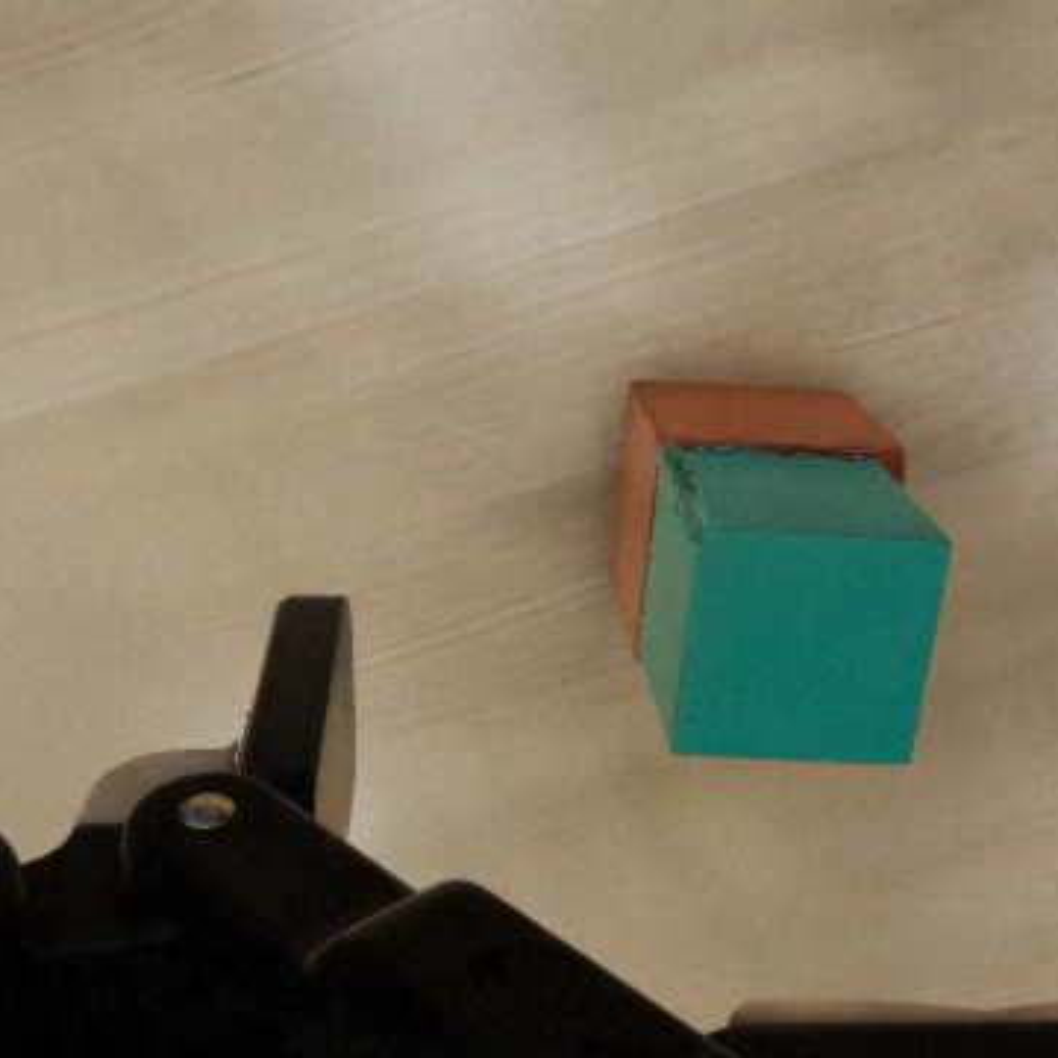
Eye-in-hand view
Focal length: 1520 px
Could you work out the distance between the green block seen at (786,659) and the red-orange block seen at (700,407)? In cm, please. Number only. 7.6
how wide the green block seen at (786,659) is? In cm, please. Number only. 5.8
Looking at this photo, is the red-orange block seen at (700,407) or the green block seen at (786,659) farther from where the picture was taken? red-orange block
